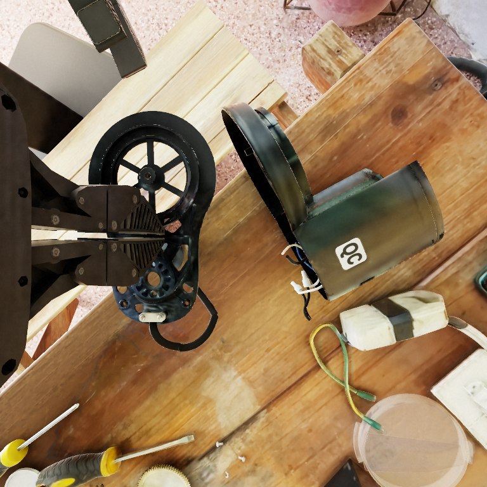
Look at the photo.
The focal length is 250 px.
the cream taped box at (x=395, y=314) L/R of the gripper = right
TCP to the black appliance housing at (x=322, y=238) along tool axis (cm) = 0.6
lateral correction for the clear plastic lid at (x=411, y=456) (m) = right: 0.251
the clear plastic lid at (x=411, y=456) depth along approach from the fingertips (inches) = 2.7
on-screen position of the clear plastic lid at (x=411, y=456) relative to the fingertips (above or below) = below
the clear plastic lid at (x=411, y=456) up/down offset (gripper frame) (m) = down: 0.232
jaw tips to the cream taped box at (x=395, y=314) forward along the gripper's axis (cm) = 5.0
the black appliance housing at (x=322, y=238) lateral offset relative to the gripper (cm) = right: 14.2
